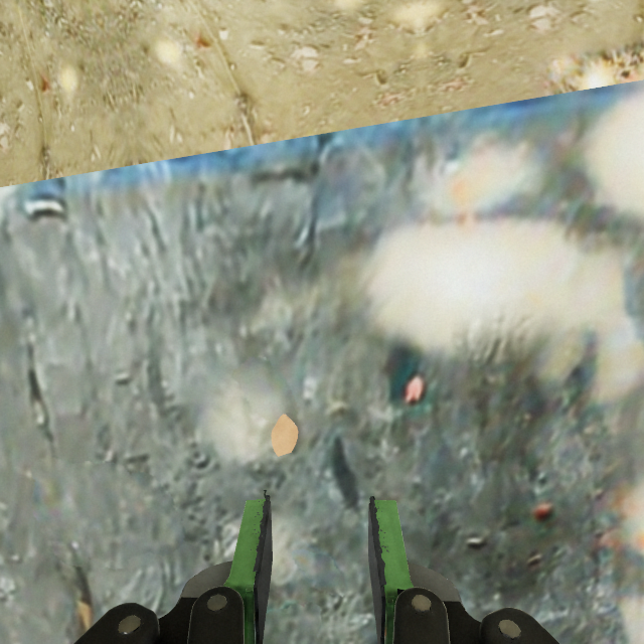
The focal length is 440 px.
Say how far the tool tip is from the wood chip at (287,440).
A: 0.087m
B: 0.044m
B
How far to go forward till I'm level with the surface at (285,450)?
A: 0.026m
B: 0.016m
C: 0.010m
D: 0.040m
D
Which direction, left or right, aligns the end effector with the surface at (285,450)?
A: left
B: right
A
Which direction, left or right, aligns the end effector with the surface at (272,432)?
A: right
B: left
B
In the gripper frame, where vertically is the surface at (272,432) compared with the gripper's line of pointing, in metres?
0.013m up.
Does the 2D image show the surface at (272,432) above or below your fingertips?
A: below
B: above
B
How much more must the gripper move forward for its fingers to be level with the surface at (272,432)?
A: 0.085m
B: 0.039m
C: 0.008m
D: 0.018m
B
